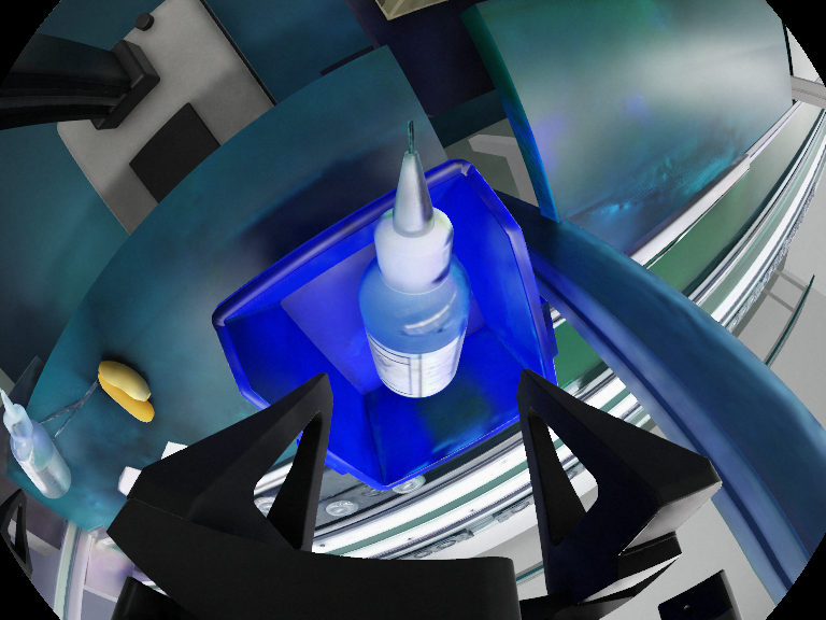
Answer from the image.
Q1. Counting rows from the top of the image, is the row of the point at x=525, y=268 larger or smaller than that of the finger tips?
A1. smaller

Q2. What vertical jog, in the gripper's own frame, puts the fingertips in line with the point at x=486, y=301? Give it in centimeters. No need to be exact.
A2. down 2 centimeters

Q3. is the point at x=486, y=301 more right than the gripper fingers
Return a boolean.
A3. true

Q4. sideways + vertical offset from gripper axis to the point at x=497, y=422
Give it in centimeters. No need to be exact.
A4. right 5 centimeters, down 8 centimeters

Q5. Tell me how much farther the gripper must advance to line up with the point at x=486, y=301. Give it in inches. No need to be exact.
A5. 4 inches

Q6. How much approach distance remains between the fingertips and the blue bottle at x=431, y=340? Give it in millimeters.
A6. 31 millimeters

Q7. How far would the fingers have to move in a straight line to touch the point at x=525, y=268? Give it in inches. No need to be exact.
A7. 3 inches

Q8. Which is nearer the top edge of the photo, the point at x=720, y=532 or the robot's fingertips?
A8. the robot's fingertips

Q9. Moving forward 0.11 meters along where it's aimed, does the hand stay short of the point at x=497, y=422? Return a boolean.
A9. false

